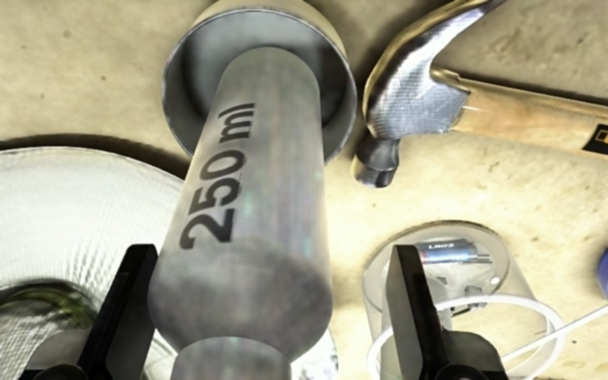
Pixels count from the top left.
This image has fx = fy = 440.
How far is the white zip tie at (x=536, y=343) laterally from where the fingertips are? (Unit: cm)
=> 14.2 cm to the right
How deep is the white zip tie at (x=536, y=343) relative to the fingertips, in the gripper's pointing direction? (Unit: cm)
=> 4.7 cm
Going 27 cm along the direction the fingers point: short of point (x=541, y=297) still? Yes or no?
=> no
How far in the gripper's pointing direction does point (x=606, y=238) lie beyond the fingertips? (Unit: cm)
=> 11.5 cm
Robot, how far forward along the approach axis is point (x=453, y=93) from your fingertips? (Unit: cm)
=> 9.2 cm
